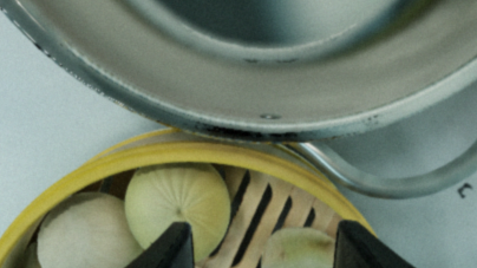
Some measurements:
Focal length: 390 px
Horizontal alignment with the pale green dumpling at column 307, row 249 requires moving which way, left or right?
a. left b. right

b

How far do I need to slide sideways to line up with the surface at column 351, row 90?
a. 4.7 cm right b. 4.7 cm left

a

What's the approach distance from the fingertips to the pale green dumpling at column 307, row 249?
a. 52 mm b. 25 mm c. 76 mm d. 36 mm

c

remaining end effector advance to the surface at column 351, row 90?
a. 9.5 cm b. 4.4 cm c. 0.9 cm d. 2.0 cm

a

